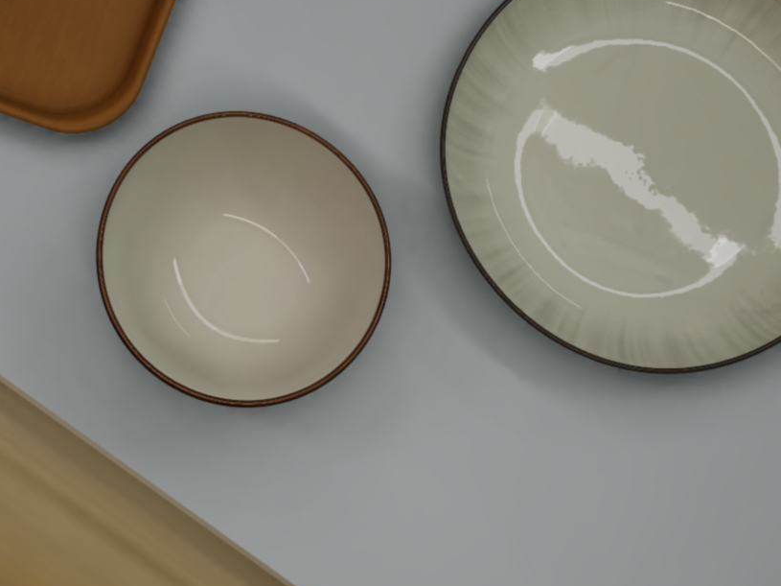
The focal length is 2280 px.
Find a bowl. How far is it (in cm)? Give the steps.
Pixel: (187, 277)
Opposite edges: (109, 193), (376, 326)
Size in pixels = sqrt((376 - 109)**2 + (326 - 193)**2) = 298 px
Real size ~ 11.6 cm
Depth = focal length * real size / size in pixels = 2280 * 11.6 / 298 = 88.8 cm
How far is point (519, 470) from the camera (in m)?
0.932
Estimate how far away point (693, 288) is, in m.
0.944
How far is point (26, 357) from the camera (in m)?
0.932
